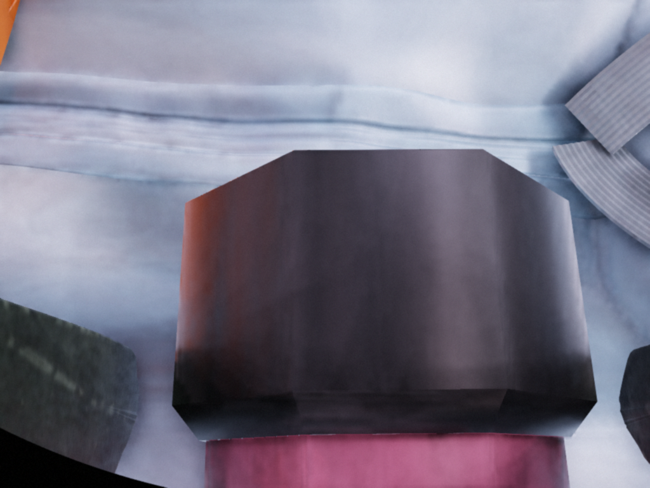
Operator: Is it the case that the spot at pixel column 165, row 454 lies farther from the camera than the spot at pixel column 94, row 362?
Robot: yes
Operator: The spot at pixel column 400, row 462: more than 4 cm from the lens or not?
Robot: yes
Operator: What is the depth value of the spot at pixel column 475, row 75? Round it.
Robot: ~18 cm
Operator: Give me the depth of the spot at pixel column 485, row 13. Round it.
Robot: ~18 cm
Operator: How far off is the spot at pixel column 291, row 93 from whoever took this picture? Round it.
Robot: ~18 cm
